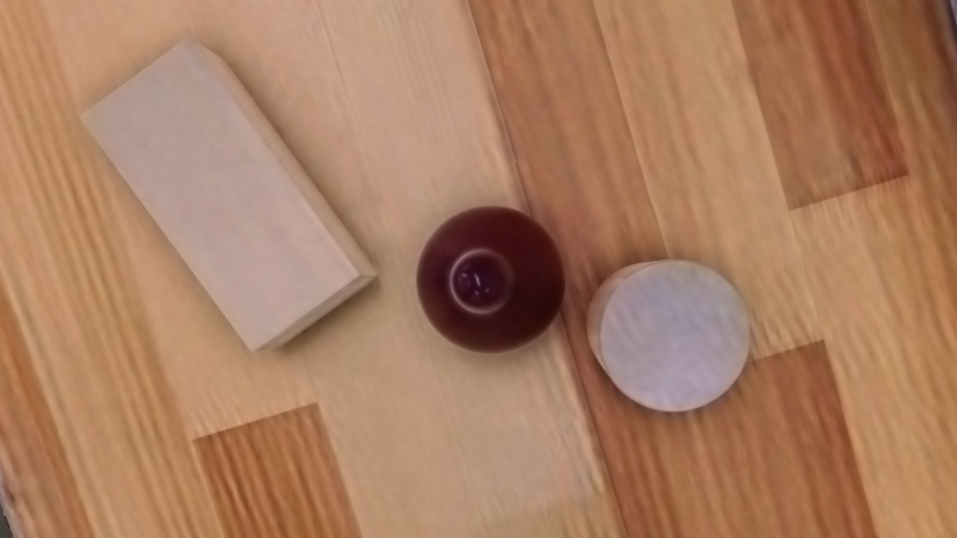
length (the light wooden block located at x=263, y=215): 62mm
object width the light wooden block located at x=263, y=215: 31mm
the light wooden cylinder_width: 33mm
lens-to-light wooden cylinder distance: 119mm
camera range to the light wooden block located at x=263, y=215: 131mm
